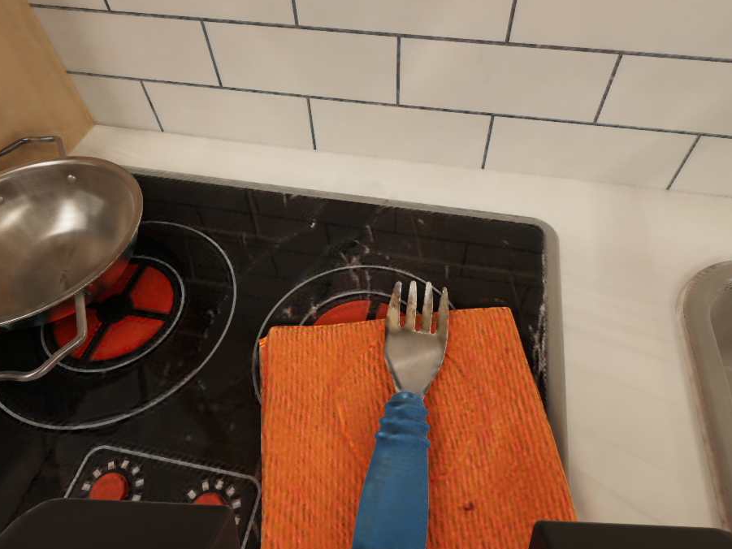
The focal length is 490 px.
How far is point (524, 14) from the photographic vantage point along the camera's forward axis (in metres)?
0.207

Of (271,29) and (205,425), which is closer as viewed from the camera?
(205,425)

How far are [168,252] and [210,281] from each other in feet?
0.099

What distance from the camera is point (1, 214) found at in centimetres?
24.3

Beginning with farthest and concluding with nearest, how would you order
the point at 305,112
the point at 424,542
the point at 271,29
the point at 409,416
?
the point at 305,112
the point at 271,29
the point at 409,416
the point at 424,542

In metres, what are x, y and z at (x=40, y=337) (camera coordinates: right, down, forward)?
(-0.141, 0.027, 0.215)

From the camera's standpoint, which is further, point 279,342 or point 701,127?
point 701,127

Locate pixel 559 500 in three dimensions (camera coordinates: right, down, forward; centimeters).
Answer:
(6.4, 7.5, 16.0)

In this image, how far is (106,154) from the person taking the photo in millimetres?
296

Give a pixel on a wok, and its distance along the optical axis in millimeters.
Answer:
(80, 208), 253 millimeters

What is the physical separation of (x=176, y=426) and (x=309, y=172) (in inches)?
6.04

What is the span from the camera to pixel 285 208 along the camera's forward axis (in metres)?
0.257

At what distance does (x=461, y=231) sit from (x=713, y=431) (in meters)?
0.131

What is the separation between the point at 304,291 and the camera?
224mm

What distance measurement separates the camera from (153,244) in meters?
0.245

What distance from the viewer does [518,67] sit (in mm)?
226

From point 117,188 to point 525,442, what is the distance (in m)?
0.216

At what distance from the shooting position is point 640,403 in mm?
191
